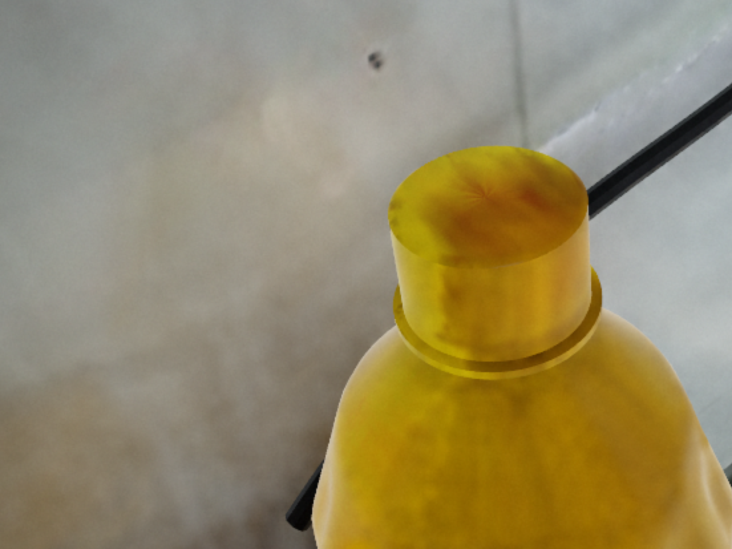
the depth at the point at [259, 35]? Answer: About 0.169 m.
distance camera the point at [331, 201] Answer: About 0.196 m.
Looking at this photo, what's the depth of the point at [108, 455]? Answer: About 0.193 m.
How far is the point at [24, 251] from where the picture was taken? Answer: About 0.163 m.
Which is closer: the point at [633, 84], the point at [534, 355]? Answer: The point at [534, 355].
